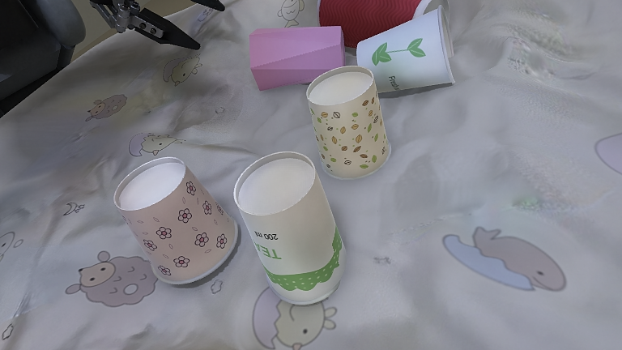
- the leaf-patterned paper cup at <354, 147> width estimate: 5.5 centimeters
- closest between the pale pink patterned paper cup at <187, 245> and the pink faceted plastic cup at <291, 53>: the pale pink patterned paper cup
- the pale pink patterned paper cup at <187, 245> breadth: 6.0 centimeters
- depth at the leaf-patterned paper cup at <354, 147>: 31.6 centimeters
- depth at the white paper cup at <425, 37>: 35.5 centimeters
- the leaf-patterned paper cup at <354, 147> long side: 9.2 centimeters
